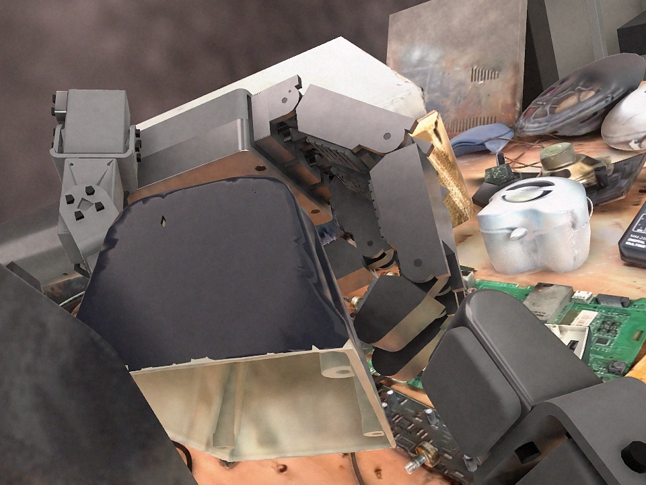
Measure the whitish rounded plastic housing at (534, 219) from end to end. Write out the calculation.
Physical size ~ 9.1 cm
Edges: (533, 177), (537, 267)
Apparent size = sqrt((537 - 533)**2 + (267 - 177)**2) = 90 px
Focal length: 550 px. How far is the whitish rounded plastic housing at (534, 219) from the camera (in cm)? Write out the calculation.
Distance = focal length * physical size / apparent size = 550 * 9.1 / 90 = 55.6 cm
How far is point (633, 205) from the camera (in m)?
0.59
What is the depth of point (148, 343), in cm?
11.9
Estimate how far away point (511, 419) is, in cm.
9.0
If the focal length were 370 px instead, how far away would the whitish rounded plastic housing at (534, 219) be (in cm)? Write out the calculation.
Distance = focal length * physical size / apparent size = 370 * 9.1 / 90 = 37.4 cm
